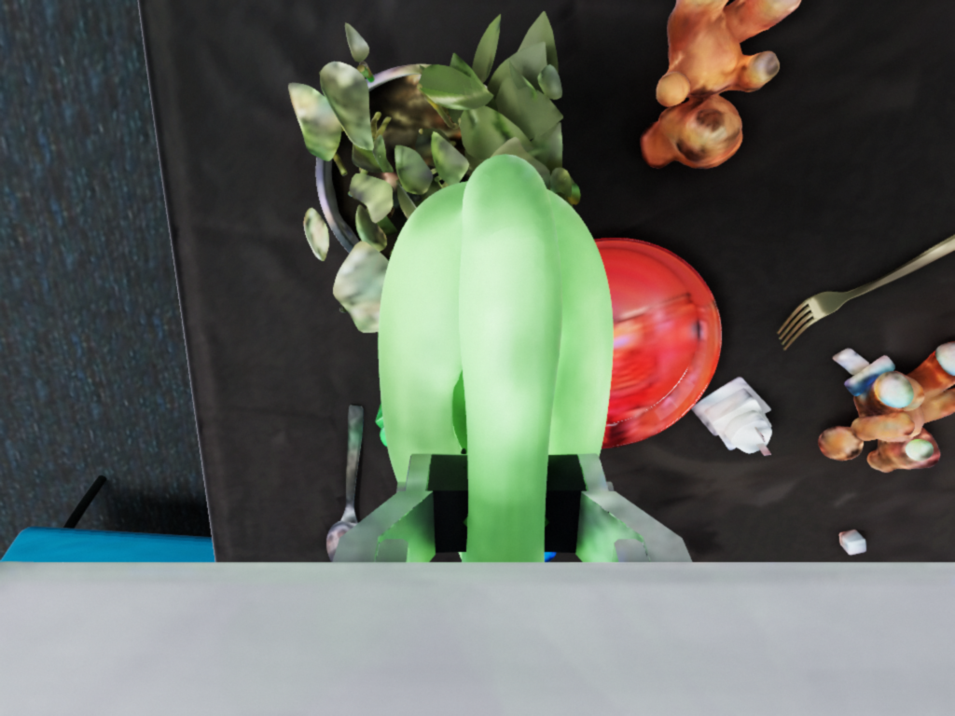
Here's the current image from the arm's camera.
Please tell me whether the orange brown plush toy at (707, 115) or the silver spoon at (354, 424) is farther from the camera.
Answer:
The silver spoon, it's more distant.
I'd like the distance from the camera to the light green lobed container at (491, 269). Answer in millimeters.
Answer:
The light green lobed container at (491, 269) sits about 117 millimeters away.
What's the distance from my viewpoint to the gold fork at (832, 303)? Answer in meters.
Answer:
Depth: 0.544 meters.
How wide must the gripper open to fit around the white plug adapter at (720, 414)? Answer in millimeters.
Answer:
Something like 74 millimeters.
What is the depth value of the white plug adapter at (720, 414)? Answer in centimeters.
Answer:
Roughly 57.3 centimeters from the viewpoint.
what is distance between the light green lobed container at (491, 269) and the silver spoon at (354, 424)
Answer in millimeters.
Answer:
They're about 505 millimeters apart.
